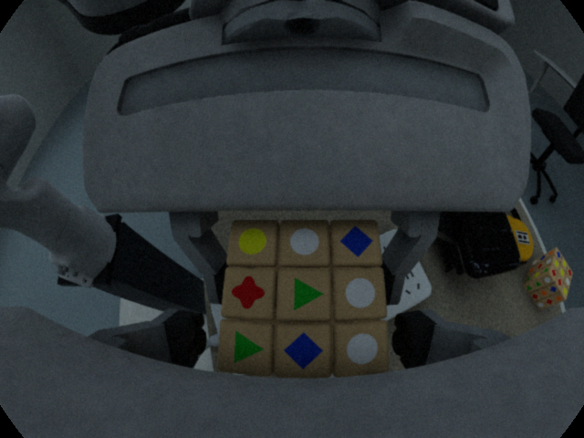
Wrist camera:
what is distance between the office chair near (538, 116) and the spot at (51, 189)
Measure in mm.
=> 2271 mm
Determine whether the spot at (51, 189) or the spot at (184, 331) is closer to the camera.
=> The nearer one is the spot at (184, 331).
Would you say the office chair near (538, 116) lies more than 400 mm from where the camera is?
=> Yes
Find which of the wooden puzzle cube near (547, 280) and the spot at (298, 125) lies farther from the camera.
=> My answer is the wooden puzzle cube near (547, 280).
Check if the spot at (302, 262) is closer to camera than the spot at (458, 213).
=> Yes
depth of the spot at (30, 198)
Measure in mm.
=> I'd estimate 213 mm.
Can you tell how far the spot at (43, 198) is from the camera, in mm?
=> Roughly 241 mm from the viewpoint.
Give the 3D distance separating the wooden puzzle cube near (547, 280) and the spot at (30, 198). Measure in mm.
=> It comes to 759 mm.
